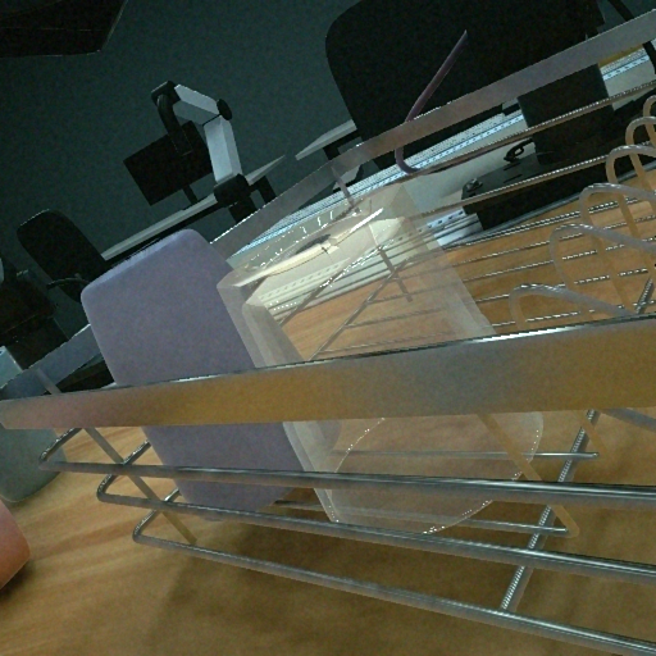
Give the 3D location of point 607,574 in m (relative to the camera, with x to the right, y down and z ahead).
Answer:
(0.053, 0.047, 0.118)

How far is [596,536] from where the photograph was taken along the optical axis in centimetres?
19.6

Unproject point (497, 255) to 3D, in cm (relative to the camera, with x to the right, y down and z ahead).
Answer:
(10.2, -4.3, 37.4)

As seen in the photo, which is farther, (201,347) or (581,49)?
(581,49)

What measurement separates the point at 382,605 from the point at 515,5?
0.397m

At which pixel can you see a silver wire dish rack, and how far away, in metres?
[579, 377], 0.085 metres

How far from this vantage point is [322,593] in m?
0.233

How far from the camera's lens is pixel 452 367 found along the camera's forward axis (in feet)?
0.318

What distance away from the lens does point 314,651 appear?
0.691 ft

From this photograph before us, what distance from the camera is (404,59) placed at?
6.323 ft

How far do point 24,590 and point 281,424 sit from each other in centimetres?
22.1

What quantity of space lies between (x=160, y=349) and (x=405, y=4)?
195.1 cm

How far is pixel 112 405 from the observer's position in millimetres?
180

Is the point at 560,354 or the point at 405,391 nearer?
the point at 560,354

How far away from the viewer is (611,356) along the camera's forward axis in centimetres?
8.0

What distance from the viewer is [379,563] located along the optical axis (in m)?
0.233

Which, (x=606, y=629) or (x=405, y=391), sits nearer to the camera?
(x=405, y=391)

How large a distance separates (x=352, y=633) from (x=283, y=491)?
0.059 m
